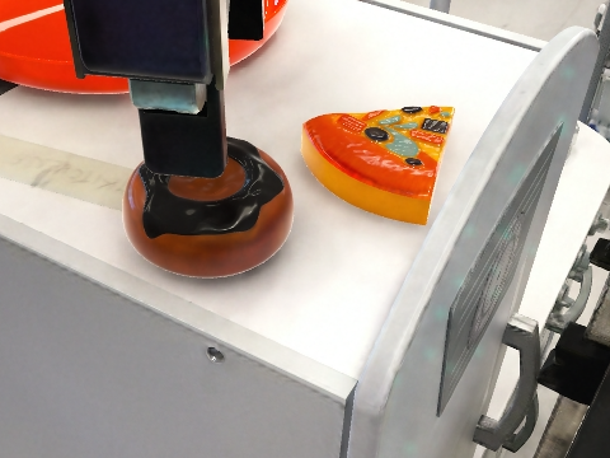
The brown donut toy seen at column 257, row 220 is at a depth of 267 millimetres.
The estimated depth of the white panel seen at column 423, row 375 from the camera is 275 millimetres.
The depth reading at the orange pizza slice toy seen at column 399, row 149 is 310 millimetres.
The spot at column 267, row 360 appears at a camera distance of 247 millimetres.
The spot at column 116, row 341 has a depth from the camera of 289 millimetres.
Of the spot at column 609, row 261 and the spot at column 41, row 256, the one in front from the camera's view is the spot at column 41, row 256.
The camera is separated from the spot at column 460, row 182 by 250 millimetres.
